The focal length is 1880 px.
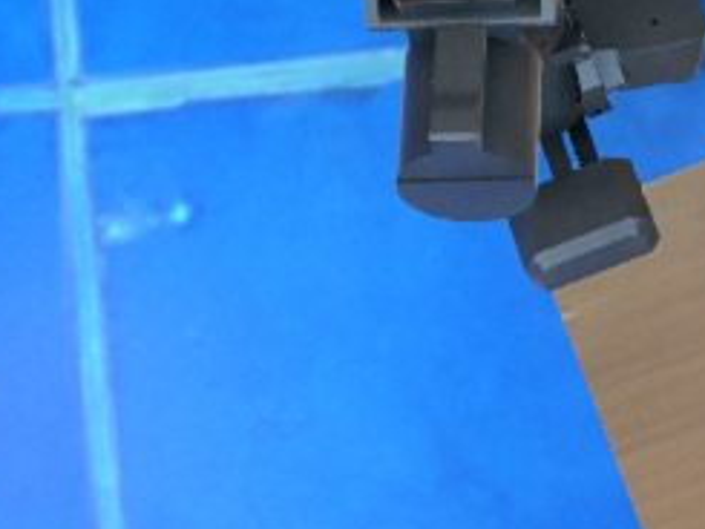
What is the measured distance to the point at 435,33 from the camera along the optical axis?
76.1 centimetres

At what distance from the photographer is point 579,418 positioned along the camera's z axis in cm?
167.9

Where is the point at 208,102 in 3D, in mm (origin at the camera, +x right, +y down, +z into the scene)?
(-136, -154, 1820)

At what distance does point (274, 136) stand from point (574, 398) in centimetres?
38.1

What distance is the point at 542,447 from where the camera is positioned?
1.680 metres

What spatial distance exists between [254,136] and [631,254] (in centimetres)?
99.1

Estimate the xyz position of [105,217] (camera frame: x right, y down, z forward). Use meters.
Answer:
(-0.234, -0.044, 1.813)

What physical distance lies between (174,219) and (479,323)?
0.310 metres

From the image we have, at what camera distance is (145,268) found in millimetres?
1793

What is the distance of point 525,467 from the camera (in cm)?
167.9

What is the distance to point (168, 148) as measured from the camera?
71.55 inches

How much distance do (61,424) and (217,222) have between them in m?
0.238

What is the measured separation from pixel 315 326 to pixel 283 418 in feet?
0.296

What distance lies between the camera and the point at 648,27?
2.760 ft

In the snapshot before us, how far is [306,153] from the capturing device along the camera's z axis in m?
1.789

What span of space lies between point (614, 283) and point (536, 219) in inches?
8.64

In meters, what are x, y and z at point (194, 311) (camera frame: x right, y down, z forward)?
(-0.147, 0.045, 1.774)

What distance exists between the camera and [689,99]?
5.668 ft
